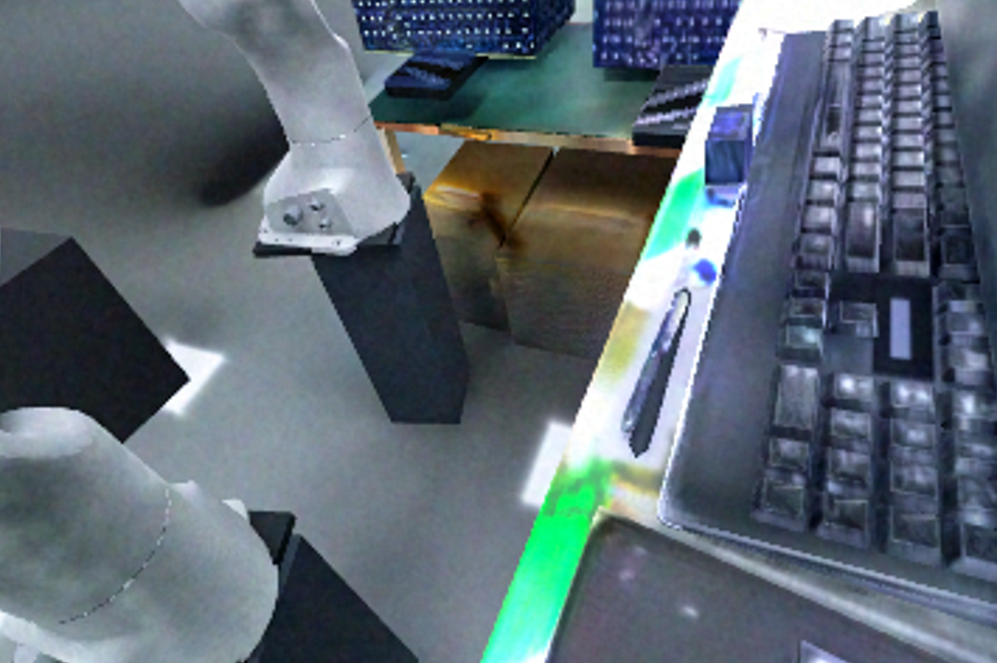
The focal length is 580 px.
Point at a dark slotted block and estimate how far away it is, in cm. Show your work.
Position in the image: (433, 71)
Opposite edges: (390, 75), (471, 75)
Span in pixels = 471 - 390 = 81 px
Physical span ≈ 15.3 cm
Distance from the camera = focal length · physical span / span in pixels = 580 · 15.3 / 81 = 109.6 cm
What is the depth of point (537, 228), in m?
1.085
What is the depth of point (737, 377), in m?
0.259
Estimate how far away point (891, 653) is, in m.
0.185
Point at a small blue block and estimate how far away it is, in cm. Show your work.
Position in the image: (731, 130)
Opposite edges: (725, 184), (731, 104)
Span in pixels = √((731 - 725)² + (184 - 104)²) = 80 px
Physical span ≈ 5.0 cm
Distance from the camera = focal length · physical span / span in pixels = 580 · 5.0 / 80 = 36.2 cm
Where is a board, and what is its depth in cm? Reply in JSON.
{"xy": [456, 18], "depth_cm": 105.3}
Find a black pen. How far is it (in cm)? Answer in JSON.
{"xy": [652, 391], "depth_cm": 26.2}
